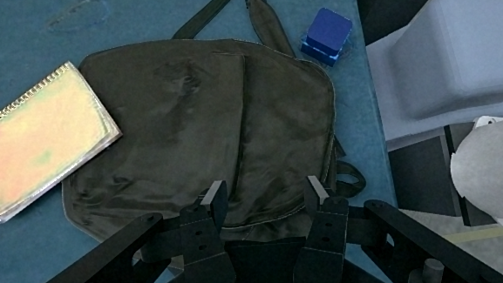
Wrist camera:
In the photo, the spiral notebook at (29, 131) is found to the left of the gripper.
The forward distance from the fingertips along the gripper's axis to the blue box at (325, 30) is 25.6cm.
The range from the camera to the spiral notebook at (29, 131) is 33.5cm.
To aim directly at point (468, 196), the end effector must shift, in its own camera frame, down.
The side offset from the fingertips to the blue box at (325, 30) works out to 9.9cm right.
Point (468, 196) is at a depth of 36.1cm.
To be level with point (56, 135), the gripper must still advance 20.7cm.
